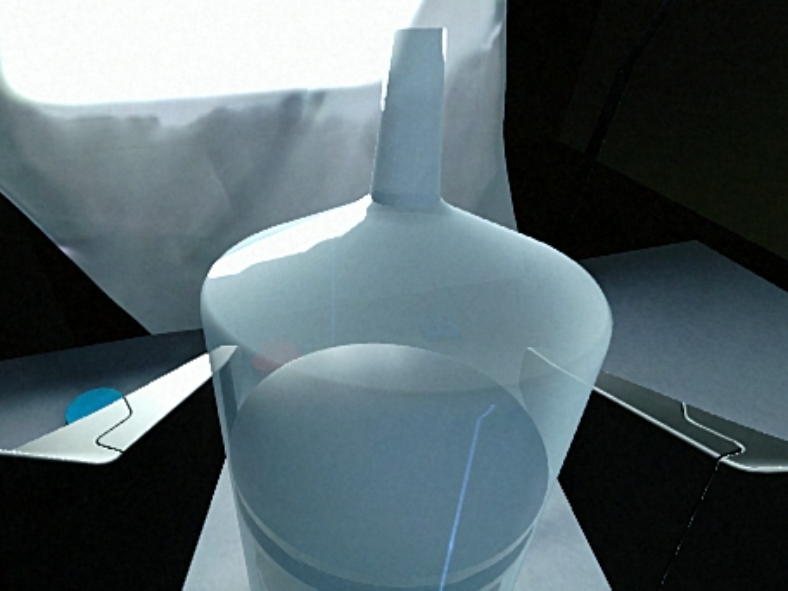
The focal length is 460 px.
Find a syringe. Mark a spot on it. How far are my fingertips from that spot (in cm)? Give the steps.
Where the fingertips would meet: at (371, 367), depth ≈ 11.2 cm
Syringe: at (434, 446), depth ≈ 5.6 cm
Ahead = object depth − fingertip depth = 5.6 − 11.2 = -5.6 cm
Right of the fingertips ≈ 0.3 cm
Down from the fingertips ≈ 0.6 cm
Total distance = √(ahead² + right² + down²) = √((-5.6)² + 0.3² + 0.6²) = 5.6 cm
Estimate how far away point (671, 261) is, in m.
0.705
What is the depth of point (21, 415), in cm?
47.0
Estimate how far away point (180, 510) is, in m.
0.078
